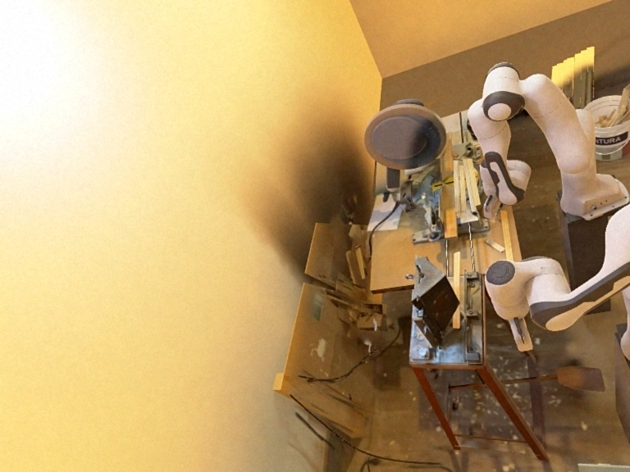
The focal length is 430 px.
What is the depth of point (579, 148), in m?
1.399
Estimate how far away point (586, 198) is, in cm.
160.8
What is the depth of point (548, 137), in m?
1.450
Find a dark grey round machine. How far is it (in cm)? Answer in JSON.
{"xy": [412, 134], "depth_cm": 177.2}
